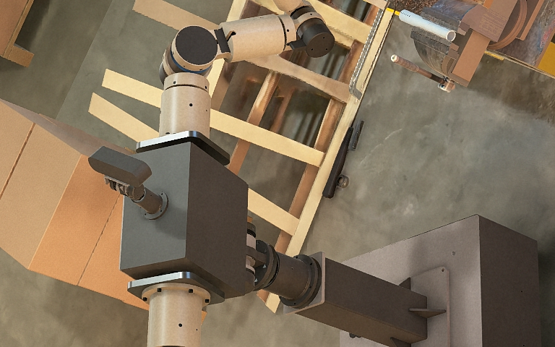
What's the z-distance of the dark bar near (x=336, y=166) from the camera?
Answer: Roughly 18.3ft.
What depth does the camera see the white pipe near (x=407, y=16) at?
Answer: I'd estimate 13.5ft.
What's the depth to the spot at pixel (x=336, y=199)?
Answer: The camera is 18.3ft from the spot at pixel (x=336, y=199).
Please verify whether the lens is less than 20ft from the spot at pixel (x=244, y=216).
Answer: yes
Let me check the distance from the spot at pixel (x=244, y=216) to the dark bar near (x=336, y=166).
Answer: Best guess: 4.4ft.
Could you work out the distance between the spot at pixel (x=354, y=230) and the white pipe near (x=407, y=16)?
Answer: Somewhere around 4.8ft.
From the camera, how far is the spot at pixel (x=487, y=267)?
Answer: I'd say 15.3ft.
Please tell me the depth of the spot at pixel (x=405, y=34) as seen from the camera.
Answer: 18.4ft from the camera.
